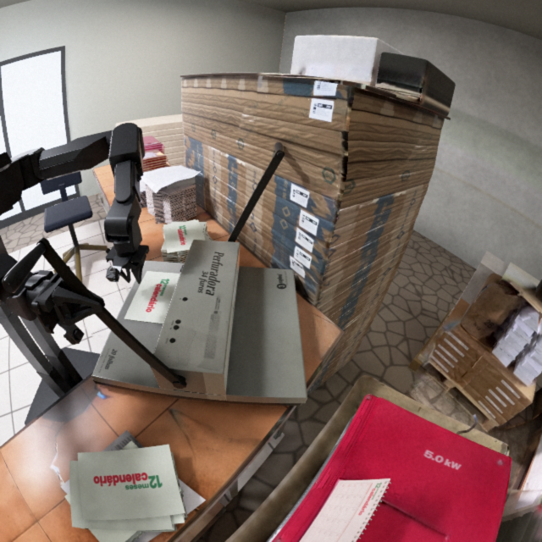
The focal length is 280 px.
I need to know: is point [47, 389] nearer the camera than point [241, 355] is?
No
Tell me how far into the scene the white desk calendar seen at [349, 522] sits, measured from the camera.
About 29.3 centimetres.
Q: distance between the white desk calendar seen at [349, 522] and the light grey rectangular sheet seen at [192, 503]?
Somewhere around 28.2 centimetres.
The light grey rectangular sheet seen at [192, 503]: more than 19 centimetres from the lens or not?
Yes
